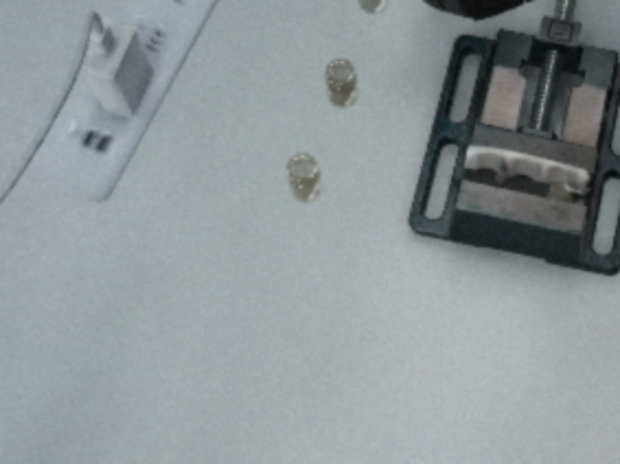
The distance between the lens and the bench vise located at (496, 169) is 689 mm.
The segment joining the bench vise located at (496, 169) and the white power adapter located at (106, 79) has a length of 246 mm.
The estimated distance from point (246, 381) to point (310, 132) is 174 mm.
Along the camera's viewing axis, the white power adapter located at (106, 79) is 714 mm out.
